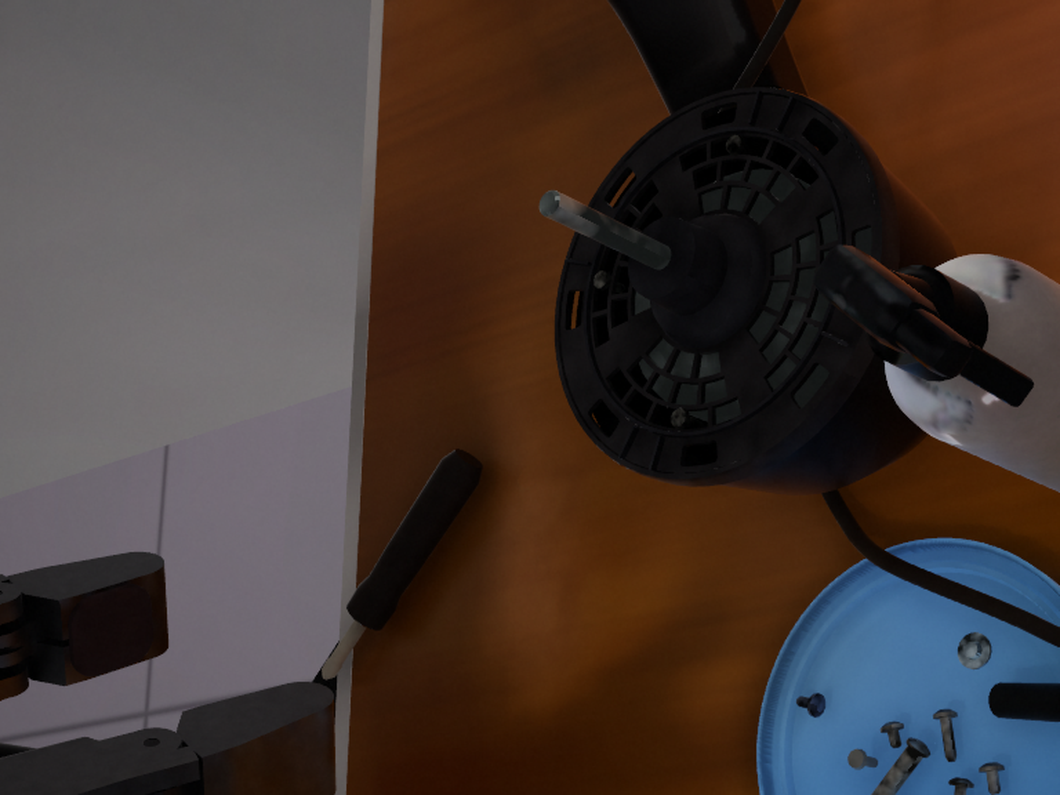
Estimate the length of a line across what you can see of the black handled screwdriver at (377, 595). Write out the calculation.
True size ≈ 11.3 cm
Opposite edges: (324, 678), (471, 454)
Size in pixels = sqrt((471 - 324)^2 + (678 - 454)^2) = 268 px
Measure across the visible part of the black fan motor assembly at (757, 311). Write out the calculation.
True size ≈ 12.9 cm
Opposite edges: (733, 90), (777, 493)
Size in pixels = sqrt((777 - 733)^2 + (493 - 90)^2) = 405 px
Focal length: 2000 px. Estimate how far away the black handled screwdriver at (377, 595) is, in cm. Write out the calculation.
Distance = focal length * true size / size in pixels = 2000 * 11.3 / 268 = 84.3 cm
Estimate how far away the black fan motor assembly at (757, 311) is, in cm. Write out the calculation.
Distance = focal length * true size / size in pixels = 2000 * 12.9 / 405 = 63.7 cm
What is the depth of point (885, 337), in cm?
46.2
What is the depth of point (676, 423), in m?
0.614
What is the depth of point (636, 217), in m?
0.651
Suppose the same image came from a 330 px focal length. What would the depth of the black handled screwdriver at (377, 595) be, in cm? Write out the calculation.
Distance = focal length * true size / size in pixels = 330 * 11.3 / 268 = 13.9 cm
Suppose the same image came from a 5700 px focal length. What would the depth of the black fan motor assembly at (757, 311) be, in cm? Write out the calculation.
Distance = focal length * true size / size in pixels = 5700 * 12.9 / 405 = 181.6 cm
